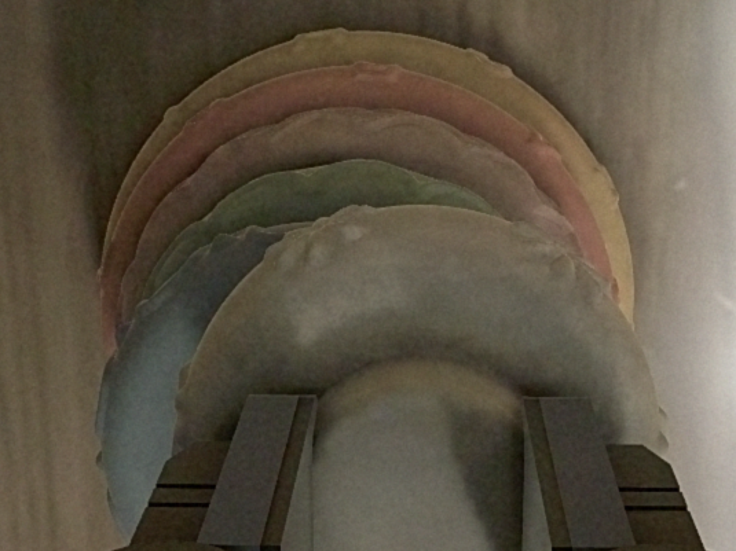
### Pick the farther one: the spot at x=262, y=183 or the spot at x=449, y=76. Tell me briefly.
The spot at x=449, y=76 is further away.

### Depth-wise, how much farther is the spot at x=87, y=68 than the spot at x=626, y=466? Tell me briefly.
Roughly 13.1cm farther from the camera.

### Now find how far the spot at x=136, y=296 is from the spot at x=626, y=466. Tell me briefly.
About 11.1cm, straight-line.

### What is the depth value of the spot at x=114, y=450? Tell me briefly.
Depth: 20.9cm.

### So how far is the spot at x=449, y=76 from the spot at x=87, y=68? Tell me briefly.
6.6cm

